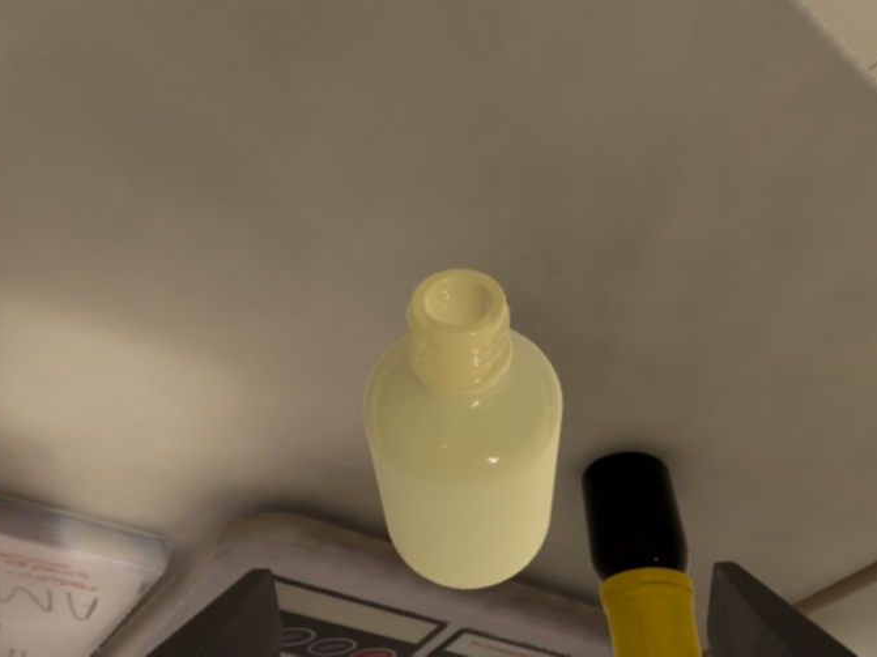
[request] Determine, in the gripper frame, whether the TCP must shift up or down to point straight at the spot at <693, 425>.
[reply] down
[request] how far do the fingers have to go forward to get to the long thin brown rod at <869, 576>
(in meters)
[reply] ~0.104m
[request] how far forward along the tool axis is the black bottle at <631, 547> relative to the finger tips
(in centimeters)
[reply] ~5.5cm
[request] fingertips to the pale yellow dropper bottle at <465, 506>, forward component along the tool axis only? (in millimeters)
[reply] ~26mm
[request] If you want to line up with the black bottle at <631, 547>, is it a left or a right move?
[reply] right
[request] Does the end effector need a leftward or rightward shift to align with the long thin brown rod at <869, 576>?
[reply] right
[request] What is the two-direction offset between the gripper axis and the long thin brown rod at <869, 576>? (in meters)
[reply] 0.130m right, 0.095m down
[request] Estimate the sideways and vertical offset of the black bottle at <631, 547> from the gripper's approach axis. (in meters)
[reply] 0.035m right, 0.040m down
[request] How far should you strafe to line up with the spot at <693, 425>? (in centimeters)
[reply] 5.4cm right
